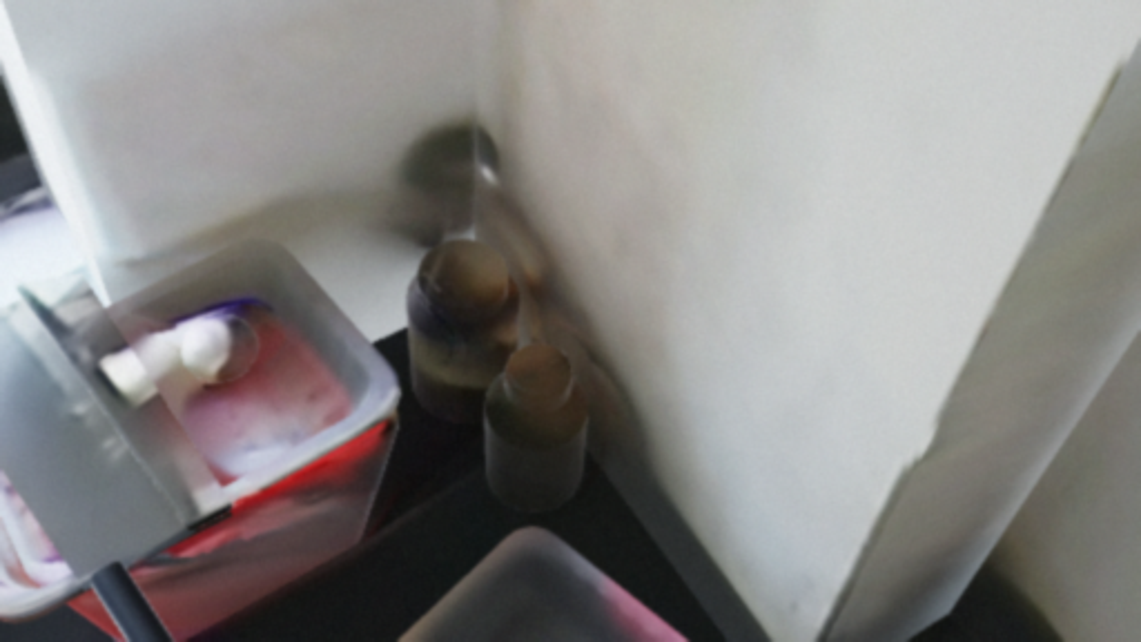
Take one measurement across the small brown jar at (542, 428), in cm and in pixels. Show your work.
Physical size ≈ 6.1 cm
Endpoints: (485, 428), (586, 428)
Size in the image = 586 − 485 = 101 px
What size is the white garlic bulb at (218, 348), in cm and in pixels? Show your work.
Physical size ≈ 3.9 cm
Endpoints: (193, 374), (245, 323)
Size in the image = √((245 − 193)² + (374 − 323)²) = 73 px
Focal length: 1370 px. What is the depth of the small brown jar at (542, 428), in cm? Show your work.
Depth = focal length × physical size / size in the image = 1370 × 6.1 / 101 = 82.7 cm
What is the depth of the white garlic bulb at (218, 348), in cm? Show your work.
Depth = focal length × physical size / size in the image = 1370 × 3.9 / 73 = 73.2 cm
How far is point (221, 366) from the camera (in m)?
0.737
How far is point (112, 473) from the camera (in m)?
0.675
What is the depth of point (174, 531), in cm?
65.9
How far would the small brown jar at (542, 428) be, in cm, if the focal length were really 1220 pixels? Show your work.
Depth = focal length × physical size / size in the image = 1220 × 6.1 / 101 = 73.7 cm
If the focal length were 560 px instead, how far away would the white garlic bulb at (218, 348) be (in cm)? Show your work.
Depth = focal length × physical size / size in the image = 560 × 3.9 / 73 = 29.9 cm
